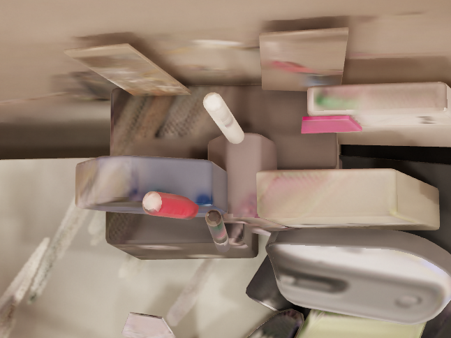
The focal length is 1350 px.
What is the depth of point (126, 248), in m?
0.658
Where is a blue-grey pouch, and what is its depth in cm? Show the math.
Location: (194, 194)
Edge pixels: (75, 181), (227, 191)
Span in the image = sqrt((227 - 75)^2 + (191 - 181)^2) = 152 px
Actual span ≈ 6.9 cm
Distance from the camera = focal length * actual span / span in the image = 1350 * 6.9 / 152 = 61.3 cm
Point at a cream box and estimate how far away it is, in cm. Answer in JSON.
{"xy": [352, 193], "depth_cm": 61.6}
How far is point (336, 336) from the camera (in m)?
0.669
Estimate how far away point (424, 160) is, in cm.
69.8
